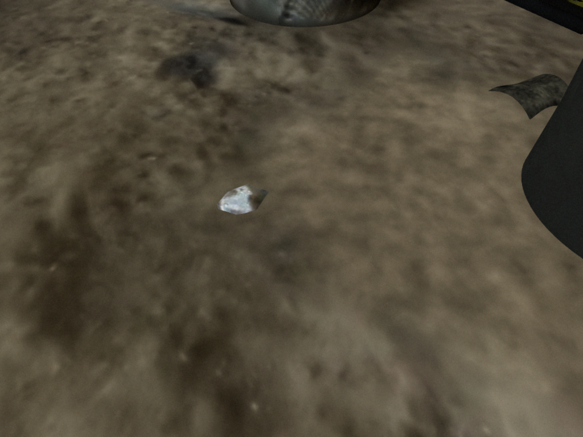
Query: How far would I have to move to get from the white scrap at (237, 200) to the dark grey sandpaper sheet at (544, 95) in a straight line?
Result: 33.4 cm
Query: Is the white scrap at (237, 200) out past 60 cm from the camera?
Result: No
Query: Tell me the distance between the camera and the dark grey sandpaper sheet at (544, 95).
Result: 35.0 cm
Query: In this picture, how far from the camera is the spot at pixel (345, 1)?
Result: 45.3 cm
Query: 10 cm — is the spot at pixel (530, 199) closer than that to the camera?
Result: No
Query: Hey, which is nearer the camera, the spot at pixel (541, 82) or the spot at pixel (573, 83)?
Result: The spot at pixel (573, 83)
Query: Which sits closer to the camera, the spot at pixel (575, 218) or the spot at pixel (282, 24), in this frame?
Result: The spot at pixel (575, 218)
